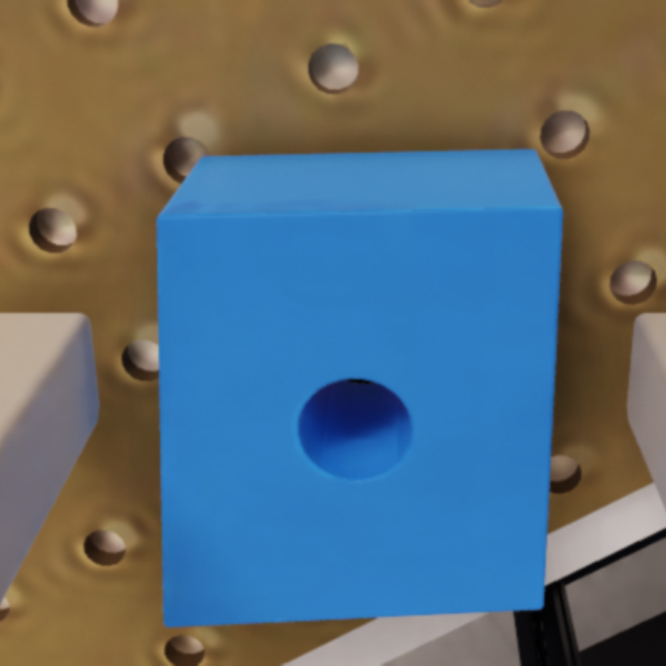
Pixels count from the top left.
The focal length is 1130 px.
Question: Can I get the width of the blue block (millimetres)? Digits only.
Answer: 52

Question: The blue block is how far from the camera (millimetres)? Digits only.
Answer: 143

